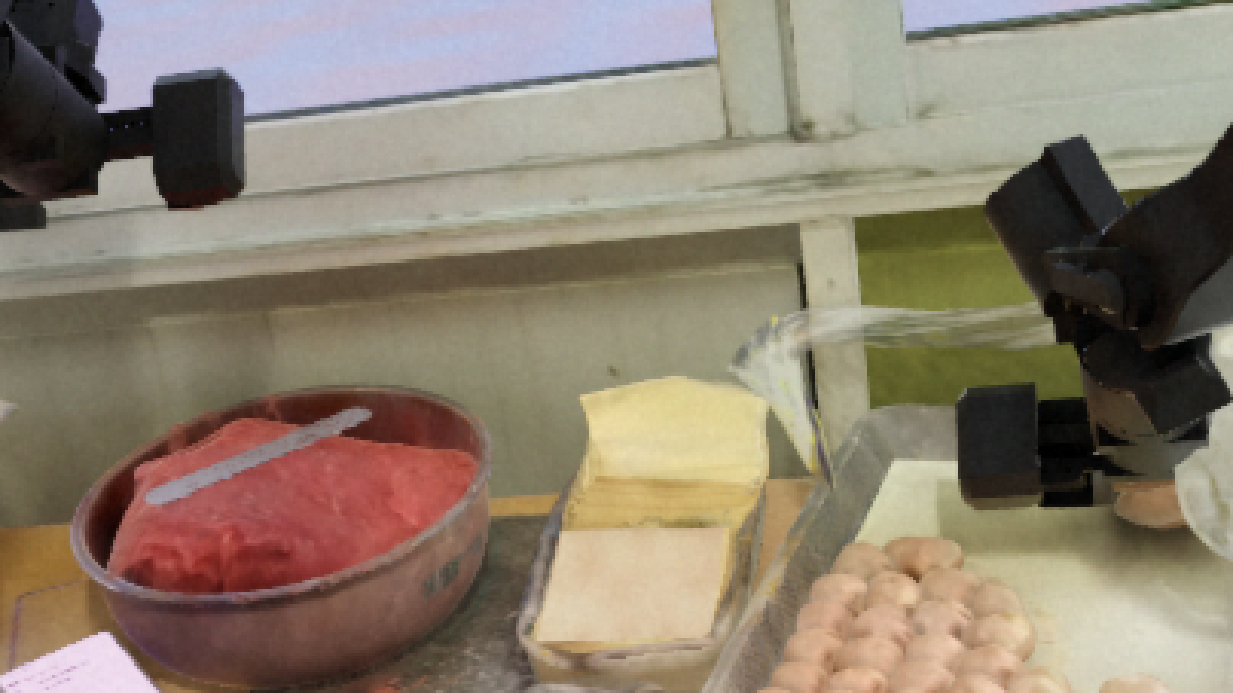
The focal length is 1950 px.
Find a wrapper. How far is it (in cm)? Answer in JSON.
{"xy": [666, 599], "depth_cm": 102.1}
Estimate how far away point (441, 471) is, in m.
1.12
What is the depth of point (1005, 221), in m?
0.92
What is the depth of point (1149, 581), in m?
1.01
